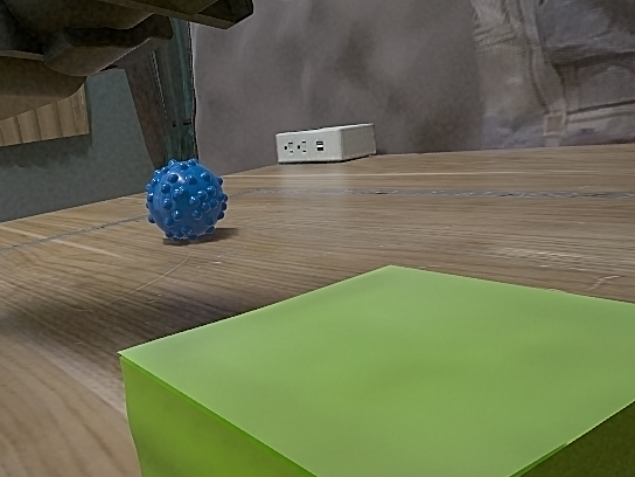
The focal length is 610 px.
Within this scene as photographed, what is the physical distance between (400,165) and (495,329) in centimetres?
67.8

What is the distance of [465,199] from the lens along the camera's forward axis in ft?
1.571

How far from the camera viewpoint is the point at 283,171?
864mm

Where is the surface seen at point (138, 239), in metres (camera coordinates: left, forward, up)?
(0.145, 0.475, 0.000)

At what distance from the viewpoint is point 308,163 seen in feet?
3.012

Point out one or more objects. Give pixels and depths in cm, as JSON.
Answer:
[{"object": "blue spiky ball", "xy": [200, 202], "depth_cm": 42.6}, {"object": "white box", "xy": [314, 150], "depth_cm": 90.0}]

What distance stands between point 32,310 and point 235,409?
0.280m

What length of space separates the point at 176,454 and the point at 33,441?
11.9cm

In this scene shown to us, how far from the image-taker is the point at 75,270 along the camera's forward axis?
0.386 metres

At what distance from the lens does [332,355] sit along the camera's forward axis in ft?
0.249

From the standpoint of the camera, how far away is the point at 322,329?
0.086 meters

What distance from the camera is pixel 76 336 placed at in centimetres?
25.5

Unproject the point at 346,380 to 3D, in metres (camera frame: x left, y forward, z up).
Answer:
(-0.003, 0.068, -0.016)

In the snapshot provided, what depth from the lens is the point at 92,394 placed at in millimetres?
194
